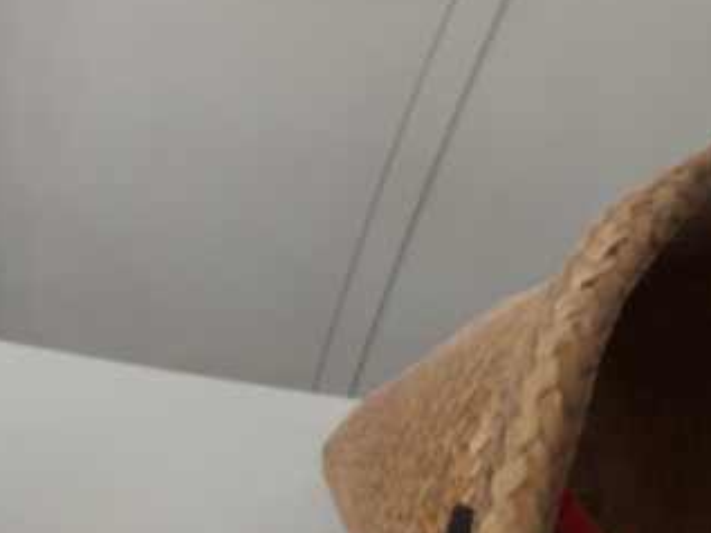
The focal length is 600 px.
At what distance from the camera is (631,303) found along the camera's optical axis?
0.269 meters

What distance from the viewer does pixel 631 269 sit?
102 millimetres

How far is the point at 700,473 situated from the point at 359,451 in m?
0.208

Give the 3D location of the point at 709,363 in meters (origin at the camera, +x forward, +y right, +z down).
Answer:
(0.265, 0.180, 0.047)

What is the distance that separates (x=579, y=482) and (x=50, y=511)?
345mm

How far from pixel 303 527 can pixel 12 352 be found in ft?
0.894

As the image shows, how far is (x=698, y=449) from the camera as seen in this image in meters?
0.290

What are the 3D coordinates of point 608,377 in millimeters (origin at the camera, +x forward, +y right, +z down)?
(337, 154, 67)

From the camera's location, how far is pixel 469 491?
0.413 feet

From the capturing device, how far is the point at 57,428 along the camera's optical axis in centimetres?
38.0

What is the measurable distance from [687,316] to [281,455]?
296mm

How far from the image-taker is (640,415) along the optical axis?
326 millimetres

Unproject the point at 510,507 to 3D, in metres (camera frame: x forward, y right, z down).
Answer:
(0.088, 0.024, 0.039)

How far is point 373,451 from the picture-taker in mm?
222

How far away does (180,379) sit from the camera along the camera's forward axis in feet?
1.524

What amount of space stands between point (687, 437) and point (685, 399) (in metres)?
0.027

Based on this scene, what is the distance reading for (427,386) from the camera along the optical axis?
7.87 inches

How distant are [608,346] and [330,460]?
0.568 feet
